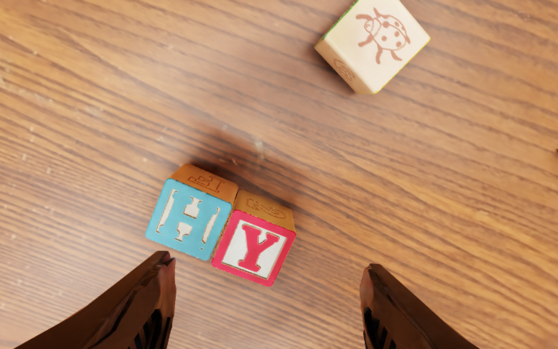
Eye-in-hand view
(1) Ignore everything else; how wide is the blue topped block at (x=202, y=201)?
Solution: 3.0 centimeters.
